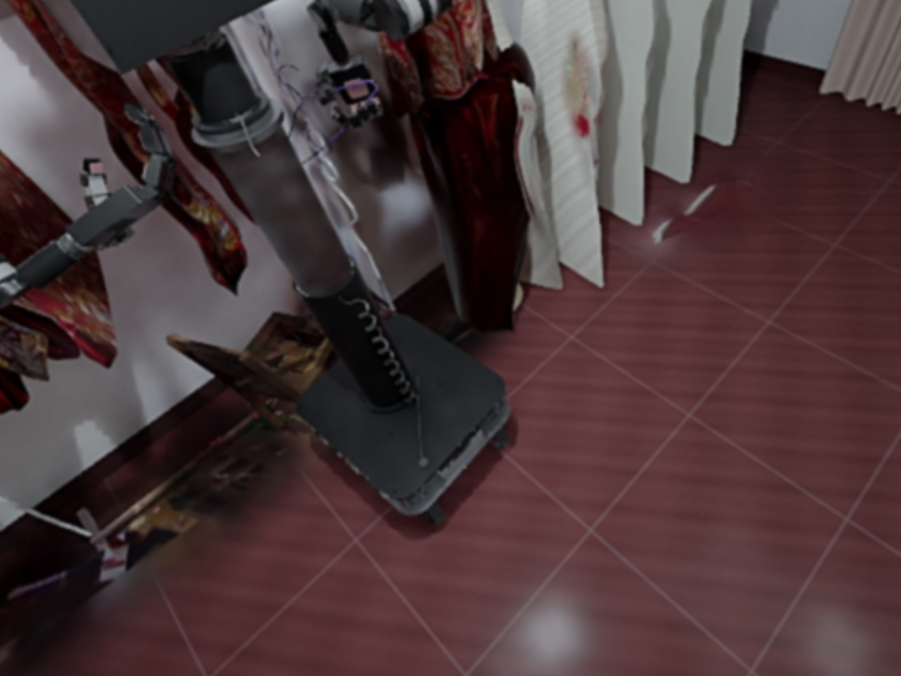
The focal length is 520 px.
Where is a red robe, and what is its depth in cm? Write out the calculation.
Location: (477, 137)
Edge pixels: (409, 128), (535, 88)
Size in the image = √((535 - 409)² + (128 - 88)²) = 132 px
Actual size ≈ 46.4 cm
Distance = focal length × actual size / size in the image = 520 × 46.4 / 132 = 182.8 cm
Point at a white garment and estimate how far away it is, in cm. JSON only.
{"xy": [561, 43], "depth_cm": 187.2}
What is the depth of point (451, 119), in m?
1.660
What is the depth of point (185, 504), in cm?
207.7
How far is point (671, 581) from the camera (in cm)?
170.0
